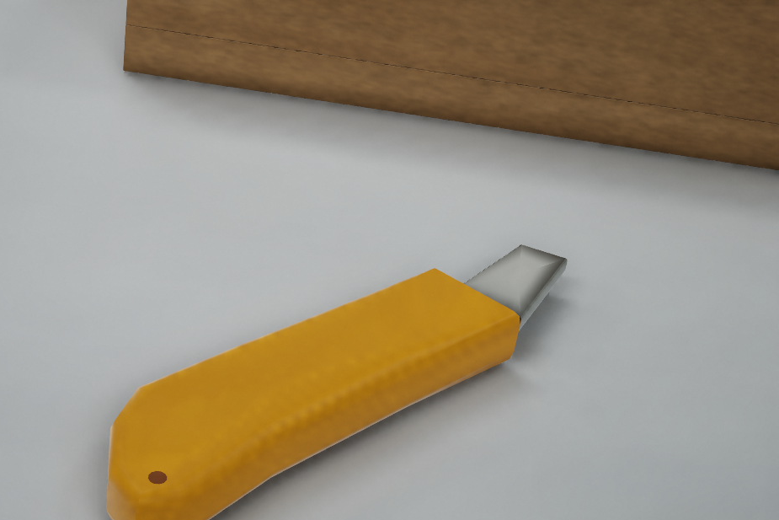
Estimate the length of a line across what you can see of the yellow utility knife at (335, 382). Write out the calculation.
Real span ≈ 3.0 cm
Endpoints: (301, 321), (361, 430)
Span in the image = √((361 − 301)² + (430 − 321)²) = 124 px
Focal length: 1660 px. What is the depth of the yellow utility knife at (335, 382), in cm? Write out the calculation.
Distance from the camera = focal length × real span ÷ span in the image = 1660 × 3.0 ÷ 124 = 40.2 cm
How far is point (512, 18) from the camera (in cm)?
49.4
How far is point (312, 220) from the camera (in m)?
0.461
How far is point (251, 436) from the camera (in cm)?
35.9
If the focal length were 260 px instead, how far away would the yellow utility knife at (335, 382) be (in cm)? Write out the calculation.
Distance from the camera = focal length × real span ÷ span in the image = 260 × 3.0 ÷ 124 = 6.3 cm
